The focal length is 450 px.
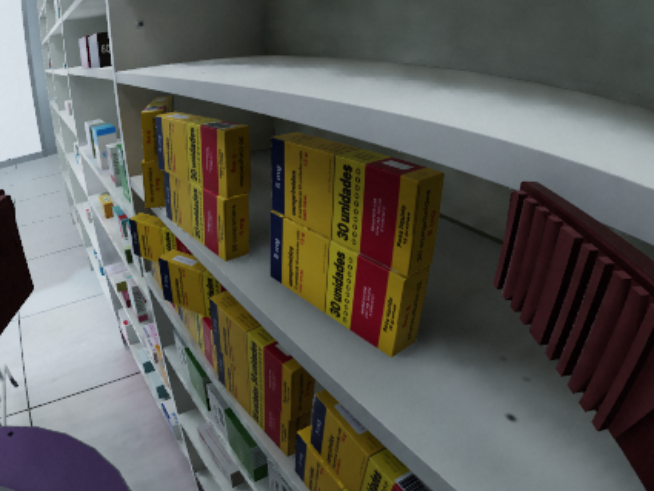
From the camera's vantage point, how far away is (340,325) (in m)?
0.278

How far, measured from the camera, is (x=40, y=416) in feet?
3.424

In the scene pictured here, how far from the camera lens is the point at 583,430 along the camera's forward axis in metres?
0.195

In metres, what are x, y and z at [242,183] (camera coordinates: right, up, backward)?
(-0.064, 0.047, -0.333)

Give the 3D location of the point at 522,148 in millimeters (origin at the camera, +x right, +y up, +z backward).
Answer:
(54, 26, -113)

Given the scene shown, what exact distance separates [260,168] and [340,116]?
41.2 centimetres

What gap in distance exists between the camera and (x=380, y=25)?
1.375 feet

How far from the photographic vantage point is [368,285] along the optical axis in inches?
9.88

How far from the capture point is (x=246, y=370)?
358 millimetres

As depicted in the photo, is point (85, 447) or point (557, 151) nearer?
point (557, 151)

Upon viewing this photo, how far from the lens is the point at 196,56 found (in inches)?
21.26

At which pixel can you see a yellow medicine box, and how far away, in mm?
(306,171), 268 mm

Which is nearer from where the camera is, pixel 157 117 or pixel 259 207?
pixel 157 117

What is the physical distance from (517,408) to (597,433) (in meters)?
0.048

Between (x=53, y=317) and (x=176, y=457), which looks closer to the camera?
(x=176, y=457)

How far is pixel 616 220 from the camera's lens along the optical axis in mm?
96

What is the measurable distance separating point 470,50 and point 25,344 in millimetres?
1628

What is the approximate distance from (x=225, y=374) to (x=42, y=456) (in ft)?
1.625
